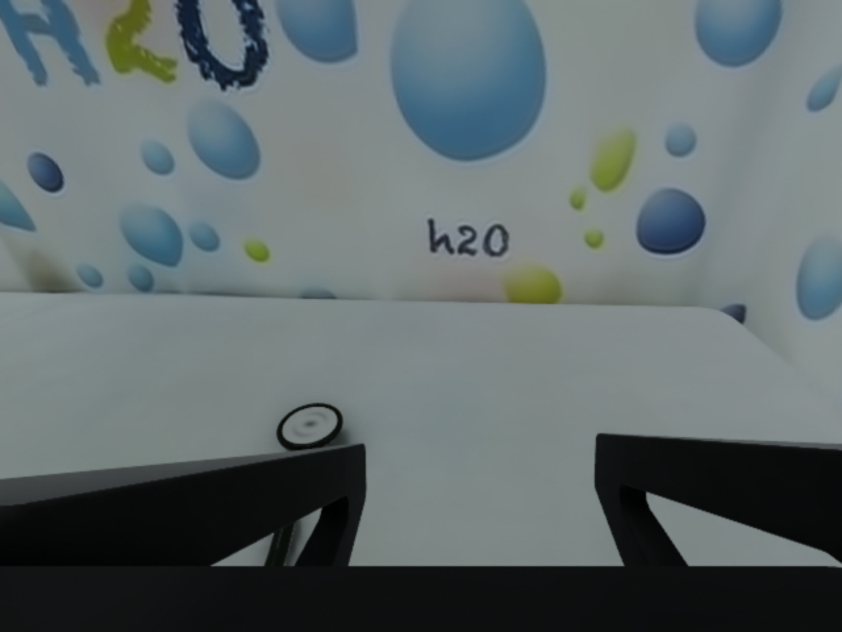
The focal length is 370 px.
Along the hand's up/down axis, how far is the surface at x=709, y=314 from the gripper's pointing line?
Offset is 1.6 cm up.
By how much, and which way, is the surface at x=740, y=344 off to the side of the gripper?
Around 22.8 cm right.
Are my finger tips less than 12 cm off from the surface at x=42, y=440? (yes/no)
No
Relative to my fingertips, how far to the side is the surface at x=709, y=314?
It comes to 23.4 cm right.
How far in front of the tool tip does the surface at x=709, y=314 sit along the approach axis, ignoring sideways offset?
26.6 cm in the pointing direction.
